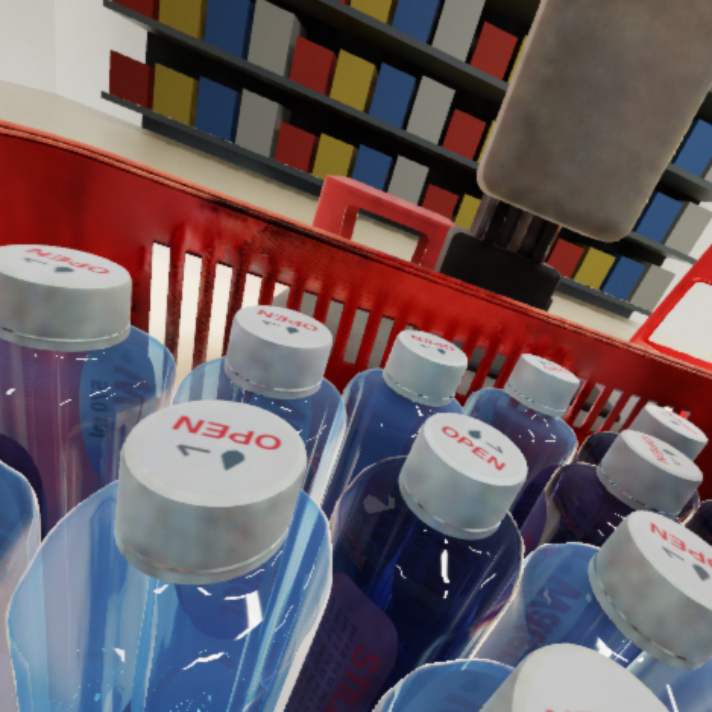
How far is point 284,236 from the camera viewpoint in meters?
0.21

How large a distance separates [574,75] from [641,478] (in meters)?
0.37

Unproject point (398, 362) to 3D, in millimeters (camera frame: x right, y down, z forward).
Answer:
(20, 3, 158)

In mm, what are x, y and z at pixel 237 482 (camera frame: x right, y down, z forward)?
(-19, 22, 73)

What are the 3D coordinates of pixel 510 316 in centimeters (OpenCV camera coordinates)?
(9.1, -2.2, 21.6)

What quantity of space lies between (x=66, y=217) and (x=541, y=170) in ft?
1.20

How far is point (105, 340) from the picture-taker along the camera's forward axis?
0.442 ft

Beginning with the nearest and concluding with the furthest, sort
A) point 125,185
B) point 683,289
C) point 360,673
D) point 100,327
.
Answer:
point 360,673 → point 100,327 → point 125,185 → point 683,289

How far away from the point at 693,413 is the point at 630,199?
23.8 cm

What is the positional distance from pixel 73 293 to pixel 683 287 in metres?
1.00

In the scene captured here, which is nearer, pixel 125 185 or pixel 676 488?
pixel 676 488

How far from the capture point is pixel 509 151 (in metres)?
0.37

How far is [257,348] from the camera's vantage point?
0.13 meters

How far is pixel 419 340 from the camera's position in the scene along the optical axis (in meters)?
0.16

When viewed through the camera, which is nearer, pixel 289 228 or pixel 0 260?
pixel 0 260

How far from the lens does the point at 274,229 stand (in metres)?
0.21

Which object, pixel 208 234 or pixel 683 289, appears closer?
pixel 208 234

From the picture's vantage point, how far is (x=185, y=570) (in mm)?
74

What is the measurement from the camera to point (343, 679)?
0.358 feet

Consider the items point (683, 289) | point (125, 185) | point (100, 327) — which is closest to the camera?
point (100, 327)

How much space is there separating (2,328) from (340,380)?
0.452ft

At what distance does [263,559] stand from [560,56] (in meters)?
0.44

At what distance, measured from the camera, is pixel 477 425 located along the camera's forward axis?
113mm
